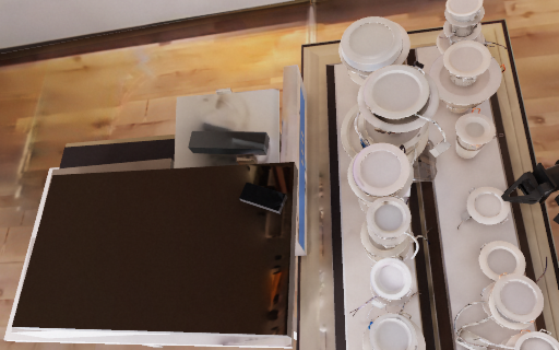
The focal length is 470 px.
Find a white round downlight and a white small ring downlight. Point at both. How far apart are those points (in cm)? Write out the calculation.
White round downlight: at (467, 26), depth ~ 119.1 cm
White small ring downlight: at (482, 129), depth ~ 114.8 cm
Gap in the image plane ~ 26.5 cm
Depth gap = 119.1 - 114.8 = 4.3 cm
Total distance = sqrt(gap in the image plane**2 + depth gap**2) = sqrt(26.5**2 + 4.3**2) = 26.8 cm
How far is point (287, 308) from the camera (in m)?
0.93
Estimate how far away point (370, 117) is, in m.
1.05
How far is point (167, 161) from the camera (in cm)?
120.9
